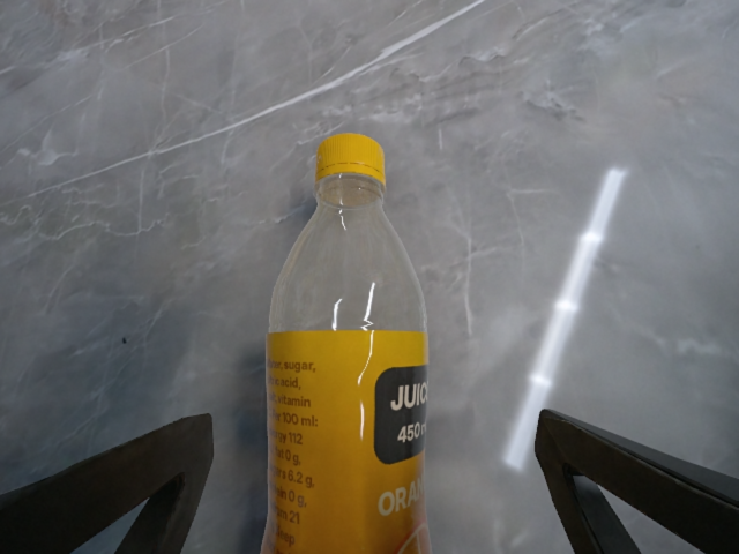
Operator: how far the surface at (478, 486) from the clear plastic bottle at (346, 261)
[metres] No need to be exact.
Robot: 0.12 m
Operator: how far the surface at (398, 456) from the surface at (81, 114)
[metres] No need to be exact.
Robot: 0.26 m
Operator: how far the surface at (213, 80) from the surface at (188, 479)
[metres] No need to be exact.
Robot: 0.21 m
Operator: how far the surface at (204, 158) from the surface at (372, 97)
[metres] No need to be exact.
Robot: 0.10 m
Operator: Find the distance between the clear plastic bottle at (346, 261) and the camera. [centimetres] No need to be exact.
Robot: 10 cm
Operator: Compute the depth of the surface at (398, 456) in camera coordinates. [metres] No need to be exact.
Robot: 0.09 m
